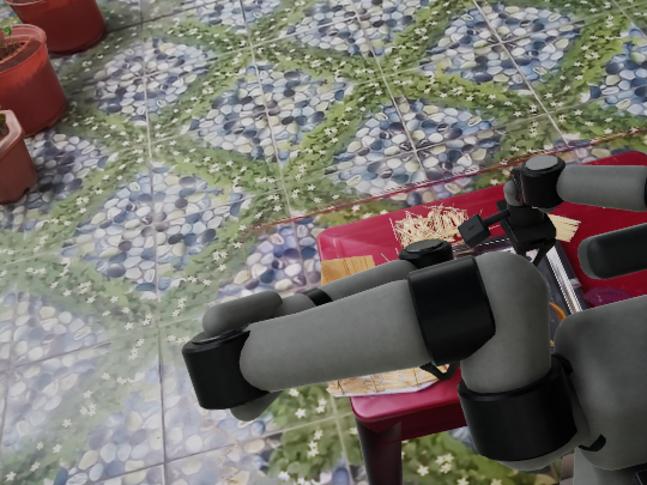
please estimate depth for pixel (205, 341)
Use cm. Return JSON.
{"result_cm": 76.6}

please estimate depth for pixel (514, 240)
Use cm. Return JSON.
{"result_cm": 131.7}

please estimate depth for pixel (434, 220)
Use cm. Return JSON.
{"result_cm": 153.4}

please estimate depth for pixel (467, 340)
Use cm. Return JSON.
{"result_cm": 69.4}

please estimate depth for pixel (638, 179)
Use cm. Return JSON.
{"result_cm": 107.0}

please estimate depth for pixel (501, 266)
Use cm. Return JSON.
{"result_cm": 69.6}

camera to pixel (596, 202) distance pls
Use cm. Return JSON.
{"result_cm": 111.7}

